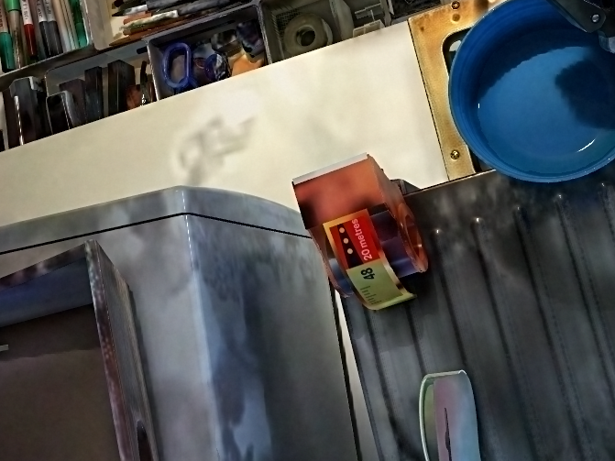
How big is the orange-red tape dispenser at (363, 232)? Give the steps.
Real size ≈ 10.1 cm
Opposite edges: (338, 162), (390, 305)
Size in the image = √((390 − 338)² + (305 − 162)²) = 152 px
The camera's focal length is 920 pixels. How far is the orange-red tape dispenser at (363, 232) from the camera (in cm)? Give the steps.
Depth = focal length × real size / size in the image = 920 × 10.1 / 152 = 61.1 cm
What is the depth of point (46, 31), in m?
1.201
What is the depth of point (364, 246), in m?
0.566
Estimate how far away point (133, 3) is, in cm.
122.3
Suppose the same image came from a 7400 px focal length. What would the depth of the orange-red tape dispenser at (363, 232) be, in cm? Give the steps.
Depth = focal length × real size / size in the image = 7400 × 10.1 / 152 = 491.7 cm
